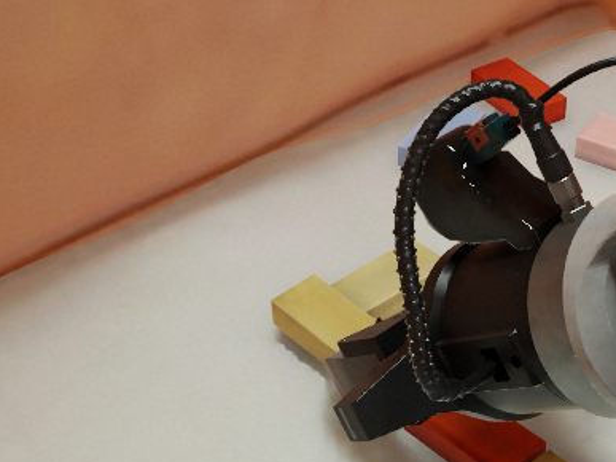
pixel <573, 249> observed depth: 437 mm
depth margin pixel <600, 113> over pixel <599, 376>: 341 mm
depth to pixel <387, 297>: 652 mm
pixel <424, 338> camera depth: 450 mm
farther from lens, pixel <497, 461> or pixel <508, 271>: pixel <497, 461>
